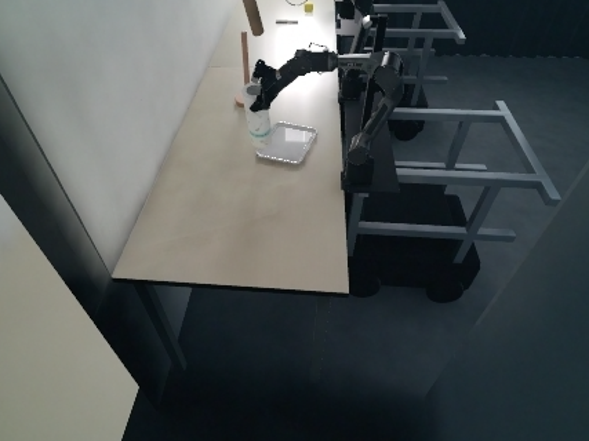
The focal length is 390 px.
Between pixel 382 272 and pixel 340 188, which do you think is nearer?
pixel 340 188

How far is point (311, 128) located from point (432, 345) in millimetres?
1124

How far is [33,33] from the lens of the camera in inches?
30.69

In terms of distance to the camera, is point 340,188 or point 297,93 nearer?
point 340,188

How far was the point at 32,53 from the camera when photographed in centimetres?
77.8

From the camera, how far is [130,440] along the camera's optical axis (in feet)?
4.969

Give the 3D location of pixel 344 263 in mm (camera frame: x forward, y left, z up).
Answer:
(1195, -150, -132)

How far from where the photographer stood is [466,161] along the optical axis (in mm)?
2769

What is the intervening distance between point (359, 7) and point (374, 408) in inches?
62.68

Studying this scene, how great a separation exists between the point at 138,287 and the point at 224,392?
2.276 feet

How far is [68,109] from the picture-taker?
0.904 meters

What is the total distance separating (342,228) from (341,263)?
149mm

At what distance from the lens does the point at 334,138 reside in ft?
5.420

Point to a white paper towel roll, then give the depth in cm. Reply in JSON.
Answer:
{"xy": [250, 90], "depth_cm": 130.1}

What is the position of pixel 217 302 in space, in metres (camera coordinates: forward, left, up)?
(1.954, 0.390, -0.413)

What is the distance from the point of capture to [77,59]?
36.76 inches

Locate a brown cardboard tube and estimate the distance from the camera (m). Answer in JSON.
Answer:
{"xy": [253, 19], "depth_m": 1.515}

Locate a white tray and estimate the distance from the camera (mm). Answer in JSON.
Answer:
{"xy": [301, 137], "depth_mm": 1652}

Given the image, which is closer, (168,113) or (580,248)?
(580,248)

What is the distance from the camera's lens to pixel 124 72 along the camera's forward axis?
3.854 ft
